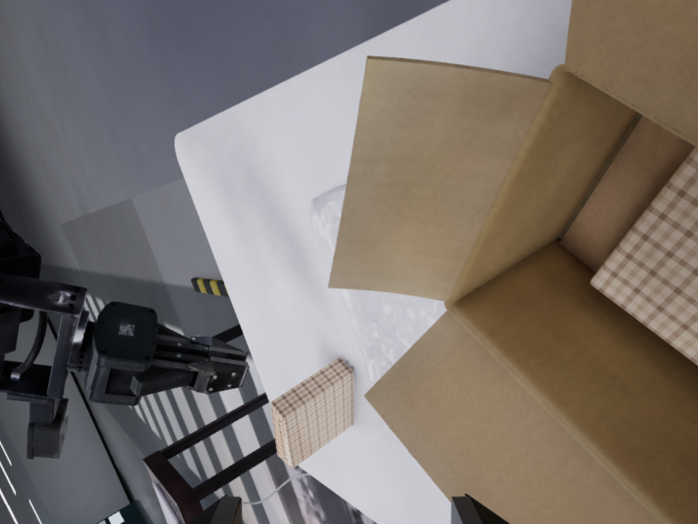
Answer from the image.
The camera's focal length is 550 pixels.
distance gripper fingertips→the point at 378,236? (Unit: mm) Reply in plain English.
Distance from the claw tips to the point at 378,236 is estimated at 123 mm.
